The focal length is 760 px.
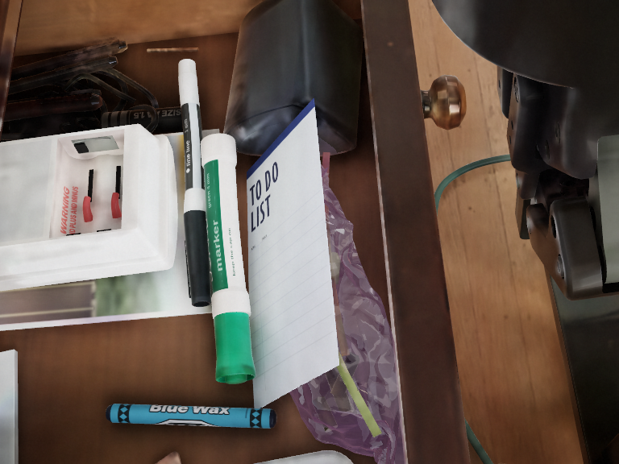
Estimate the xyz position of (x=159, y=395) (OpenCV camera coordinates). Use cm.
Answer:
(-6.8, 7.5, 34.9)

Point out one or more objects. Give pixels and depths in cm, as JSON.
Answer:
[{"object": "green marker", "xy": [223, 230], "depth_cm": 35.9}, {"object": "white to-do list sheet", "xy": [280, 193], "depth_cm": 35.9}, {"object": "slim marker", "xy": [193, 138], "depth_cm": 38.6}, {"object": "white plastic box", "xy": [94, 192], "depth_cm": 36.6}]

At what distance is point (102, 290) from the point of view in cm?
37.0

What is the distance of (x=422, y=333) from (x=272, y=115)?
14.6cm

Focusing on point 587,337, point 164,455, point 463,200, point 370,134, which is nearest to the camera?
point 164,455

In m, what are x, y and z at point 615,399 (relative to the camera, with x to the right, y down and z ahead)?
(0.298, 0.163, 0.744)

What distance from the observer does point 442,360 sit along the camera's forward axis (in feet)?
0.869

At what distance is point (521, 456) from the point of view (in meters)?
0.841

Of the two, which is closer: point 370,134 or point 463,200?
point 370,134

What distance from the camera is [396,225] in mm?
291

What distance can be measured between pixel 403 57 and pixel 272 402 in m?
0.162

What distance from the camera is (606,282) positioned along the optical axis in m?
0.178

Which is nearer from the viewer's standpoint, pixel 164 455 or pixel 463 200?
pixel 164 455

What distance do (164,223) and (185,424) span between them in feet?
0.300

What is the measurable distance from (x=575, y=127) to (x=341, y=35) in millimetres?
254

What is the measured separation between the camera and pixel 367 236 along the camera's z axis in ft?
1.228

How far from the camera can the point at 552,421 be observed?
2.798ft

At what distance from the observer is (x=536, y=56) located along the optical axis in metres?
0.149
